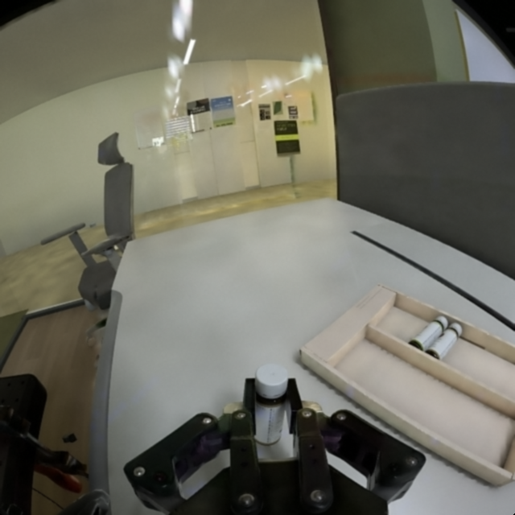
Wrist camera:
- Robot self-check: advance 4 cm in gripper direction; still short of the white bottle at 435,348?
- yes
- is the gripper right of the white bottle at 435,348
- no
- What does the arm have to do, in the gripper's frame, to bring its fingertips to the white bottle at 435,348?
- right: 20.2 cm, down: 1.9 cm, forward: 6.7 cm
